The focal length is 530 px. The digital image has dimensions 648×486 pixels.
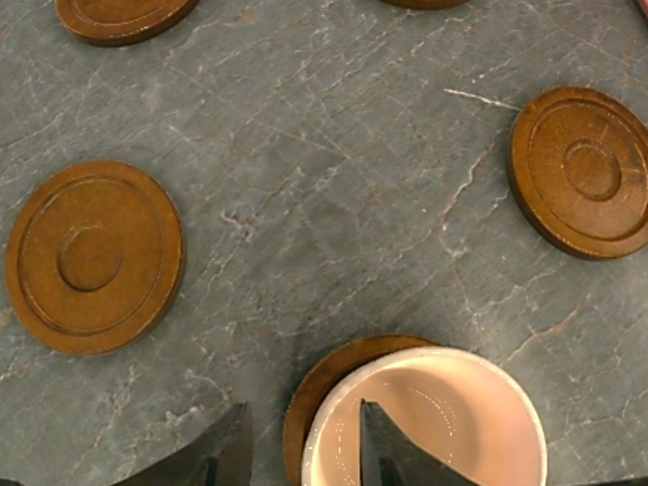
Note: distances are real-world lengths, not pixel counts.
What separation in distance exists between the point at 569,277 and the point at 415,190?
0.334 feet

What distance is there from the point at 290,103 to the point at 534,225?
0.512 feet

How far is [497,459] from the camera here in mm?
209

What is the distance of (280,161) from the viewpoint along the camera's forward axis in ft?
0.98

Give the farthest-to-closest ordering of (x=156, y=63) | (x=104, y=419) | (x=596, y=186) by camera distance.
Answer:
1. (x=156, y=63)
2. (x=596, y=186)
3. (x=104, y=419)

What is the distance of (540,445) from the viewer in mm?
169

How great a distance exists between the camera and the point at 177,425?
0.857 ft

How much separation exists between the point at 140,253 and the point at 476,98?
0.705 ft

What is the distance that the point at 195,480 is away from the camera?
0.268 ft

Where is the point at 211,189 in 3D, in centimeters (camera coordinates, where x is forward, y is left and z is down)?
(29.3, 6.2, -3.0)

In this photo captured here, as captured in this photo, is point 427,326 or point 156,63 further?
point 156,63

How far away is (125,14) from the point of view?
314 millimetres

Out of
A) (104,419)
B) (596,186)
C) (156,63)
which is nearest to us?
(104,419)

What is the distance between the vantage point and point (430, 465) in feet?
0.29

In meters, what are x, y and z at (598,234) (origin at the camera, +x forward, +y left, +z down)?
(0.280, -0.157, -0.008)

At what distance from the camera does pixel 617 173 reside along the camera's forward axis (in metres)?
0.29

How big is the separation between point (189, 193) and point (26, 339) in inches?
5.04

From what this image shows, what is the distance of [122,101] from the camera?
308mm

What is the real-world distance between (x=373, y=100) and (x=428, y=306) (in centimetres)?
12.4

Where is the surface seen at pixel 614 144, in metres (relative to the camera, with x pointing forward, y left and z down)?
(0.294, -0.179, -0.064)

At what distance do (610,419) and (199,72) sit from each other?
1.045ft

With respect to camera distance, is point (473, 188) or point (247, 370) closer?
point (247, 370)

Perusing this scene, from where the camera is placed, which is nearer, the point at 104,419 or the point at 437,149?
the point at 104,419
